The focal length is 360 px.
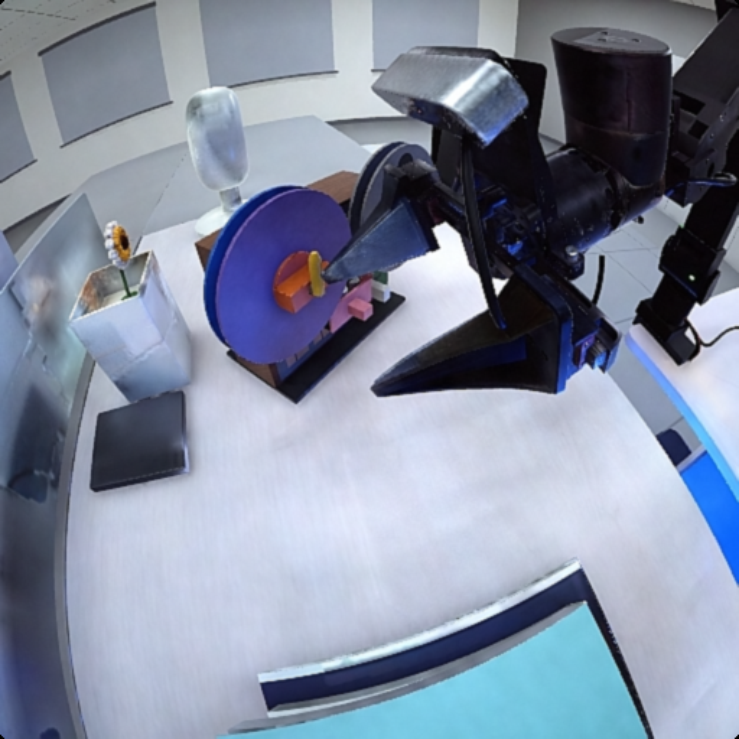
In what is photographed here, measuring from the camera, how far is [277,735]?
9.1 cm

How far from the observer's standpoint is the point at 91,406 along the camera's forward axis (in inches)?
13.02

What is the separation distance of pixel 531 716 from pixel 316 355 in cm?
34.4

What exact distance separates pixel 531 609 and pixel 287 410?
26.1 centimetres

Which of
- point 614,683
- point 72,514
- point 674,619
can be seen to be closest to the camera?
point 614,683

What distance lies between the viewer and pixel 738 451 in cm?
26.5

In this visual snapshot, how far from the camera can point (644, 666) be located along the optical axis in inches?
5.97

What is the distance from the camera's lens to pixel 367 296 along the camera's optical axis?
35.6 centimetres

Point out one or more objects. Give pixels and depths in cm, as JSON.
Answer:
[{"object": "orange knob", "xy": [296, 283], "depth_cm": 22.6}, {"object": "desk fan", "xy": [214, 160], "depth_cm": 44.1}, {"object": "square open-topped container", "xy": [110, 331], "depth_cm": 26.2}, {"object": "black notebook", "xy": [155, 442], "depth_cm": 29.1}, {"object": "sunflower decoration", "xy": [117, 241], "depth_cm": 24.5}]

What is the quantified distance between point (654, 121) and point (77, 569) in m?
0.51

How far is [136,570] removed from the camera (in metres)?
0.22

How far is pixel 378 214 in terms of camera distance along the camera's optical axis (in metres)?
0.20

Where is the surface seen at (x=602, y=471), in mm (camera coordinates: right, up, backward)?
(216, -94, -274)

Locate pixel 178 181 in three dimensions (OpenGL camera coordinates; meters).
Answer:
(-0.569, 0.560, -0.856)

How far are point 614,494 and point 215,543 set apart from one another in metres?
0.35

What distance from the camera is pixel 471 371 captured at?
156mm

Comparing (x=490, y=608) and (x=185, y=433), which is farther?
(x=185, y=433)

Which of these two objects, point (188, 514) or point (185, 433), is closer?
point (188, 514)
